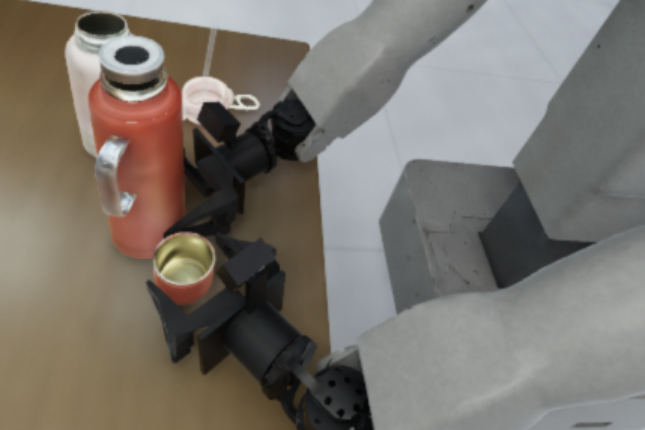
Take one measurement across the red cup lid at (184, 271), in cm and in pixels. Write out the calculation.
Real size ~ 7.6 cm
Edges: (184, 233), (184, 304)
Apparent size = 304 - 233 = 71 px
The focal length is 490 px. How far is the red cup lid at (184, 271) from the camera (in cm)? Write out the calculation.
Distance from the camera = focal length * real size / apparent size = 490 * 7.6 / 71 = 52.5 cm
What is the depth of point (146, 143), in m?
0.431
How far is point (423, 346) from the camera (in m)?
0.377
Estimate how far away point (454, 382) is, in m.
0.349
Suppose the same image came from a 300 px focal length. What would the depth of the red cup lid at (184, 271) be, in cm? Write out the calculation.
Distance from the camera = focal length * real size / apparent size = 300 * 7.6 / 71 = 32.1 cm
